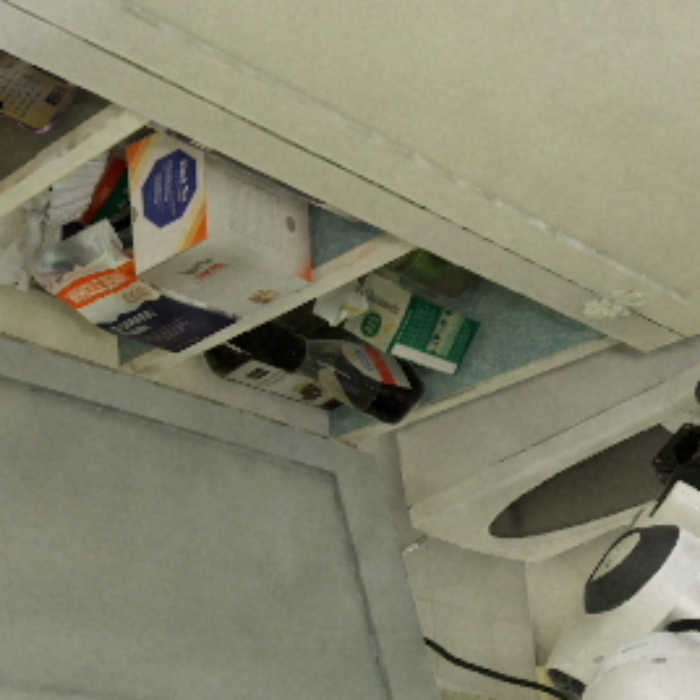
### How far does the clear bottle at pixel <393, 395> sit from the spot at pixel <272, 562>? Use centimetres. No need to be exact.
23

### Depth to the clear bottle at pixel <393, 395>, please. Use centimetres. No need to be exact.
160

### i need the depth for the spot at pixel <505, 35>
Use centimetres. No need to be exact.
99

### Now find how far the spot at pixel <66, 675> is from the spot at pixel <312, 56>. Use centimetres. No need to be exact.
55

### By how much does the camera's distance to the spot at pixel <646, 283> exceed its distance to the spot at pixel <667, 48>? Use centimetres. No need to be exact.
33

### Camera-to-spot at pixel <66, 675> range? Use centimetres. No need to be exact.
122

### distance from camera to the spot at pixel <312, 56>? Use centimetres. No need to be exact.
101

